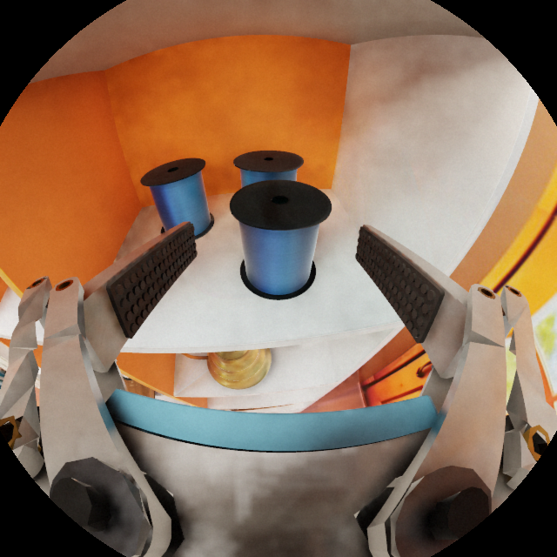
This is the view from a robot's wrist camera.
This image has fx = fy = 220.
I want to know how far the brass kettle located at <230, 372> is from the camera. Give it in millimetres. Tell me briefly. About 394 millimetres from the camera.
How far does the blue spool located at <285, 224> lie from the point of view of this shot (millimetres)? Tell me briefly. 162 millimetres from the camera.
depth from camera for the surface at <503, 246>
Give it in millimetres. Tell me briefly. That's 333 millimetres.
